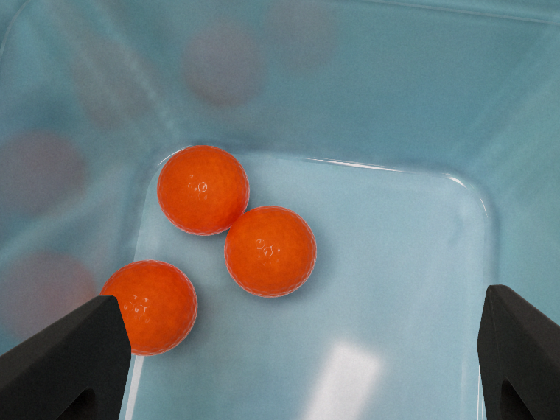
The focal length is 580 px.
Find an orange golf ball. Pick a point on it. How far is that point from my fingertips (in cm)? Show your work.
Where the fingertips would meet: pixel (300, 319), depth ~ 9.8 cm
Orange golf ball: pixel (266, 241), depth ~ 25.3 cm
Forward = object depth - fingertip depth = 25.3 - 9.8 = 15.5 cm
Right of the fingertips ~ -2.6 cm
Down from the fingertips ~ -0.9 cm
Straight-line distance = sqrt(forward**2 + right**2 + down**2) = sqrt(15.5**2 + (-2.6)**2 + (-0.9)**2) = 15.7 cm
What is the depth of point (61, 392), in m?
0.077
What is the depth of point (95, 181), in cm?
25.2
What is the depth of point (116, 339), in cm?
9.5
